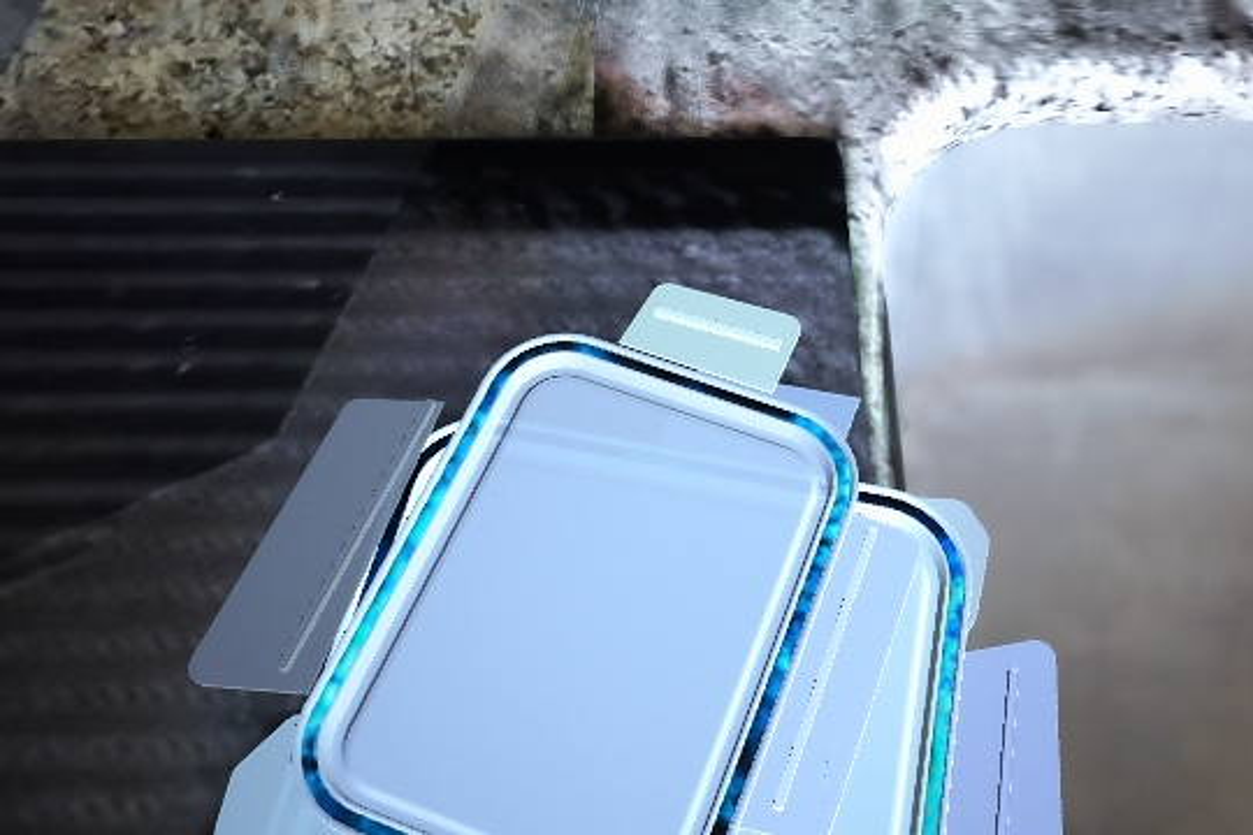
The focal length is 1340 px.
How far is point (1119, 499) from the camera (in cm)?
73.0
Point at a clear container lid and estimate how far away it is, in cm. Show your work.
Position in the image: (687, 652)
Opposite edges: (250, 558), (918, 558)
Apparent size = 918 − 250 = 668 px
Real size ≈ 20.9 cm
Distance = focal length × real size / apparent size = 1340 × 20.9 / 668 = 41.9 cm
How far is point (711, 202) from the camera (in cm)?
51.3
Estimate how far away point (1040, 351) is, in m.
0.728
